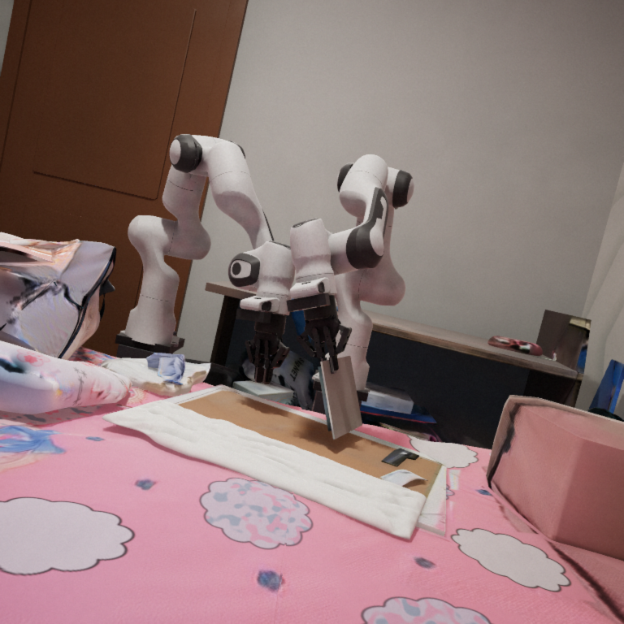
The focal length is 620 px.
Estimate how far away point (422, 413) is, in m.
2.383
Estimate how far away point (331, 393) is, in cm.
137.4
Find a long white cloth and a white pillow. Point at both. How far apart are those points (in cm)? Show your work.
Long white cloth: at (280, 467), depth ≈ 112.8 cm
White pillow: at (28, 374), depth ≈ 113.1 cm
Gap across the image ≈ 48.7 cm
Depth gap = 113.1 − 112.8 = 0.3 cm
Distance = √(gap across the image² + depth gap²) = √(48.7² + 0.3²) = 48.7 cm
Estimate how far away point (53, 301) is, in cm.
133.4
